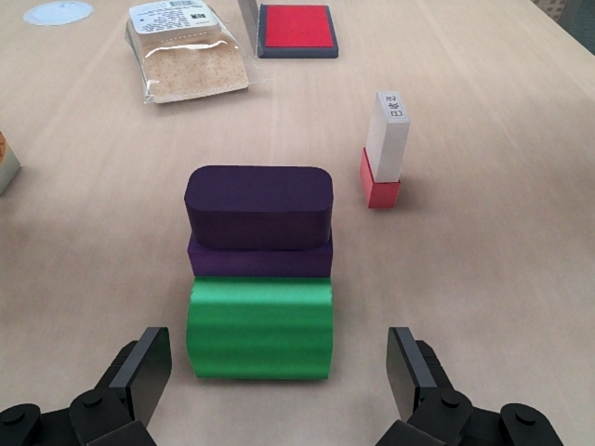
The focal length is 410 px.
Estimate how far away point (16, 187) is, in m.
0.283
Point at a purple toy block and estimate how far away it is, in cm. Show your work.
Location: (296, 218)
Edge pixels: (189, 221), (330, 221)
Apparent span = 330 - 189 = 141 px
True span ~ 5.7 cm
Distance from the camera = focal length * true span / apparent span = 410 * 5.7 / 141 = 16.6 cm
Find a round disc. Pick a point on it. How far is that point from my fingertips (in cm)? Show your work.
Where the fingertips would meet: pixel (279, 338), depth ~ 16.8 cm
Round disc: pixel (56, 18), depth ~ 48.0 cm
Ahead = object depth - fingertip depth = 48.0 - 16.8 = 31.2 cm
Right of the fingertips ~ -27.3 cm
Down from the fingertips ~ -28.5 cm
Straight-line distance = sqrt(ahead**2 + right**2 + down**2) = sqrt(31.2**2 + (-27.3)**2 + (-28.5)**2) = 50.3 cm
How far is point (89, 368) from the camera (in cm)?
19.7
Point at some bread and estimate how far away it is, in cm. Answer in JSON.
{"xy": [192, 64], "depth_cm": 34.0}
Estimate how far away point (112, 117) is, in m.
0.344
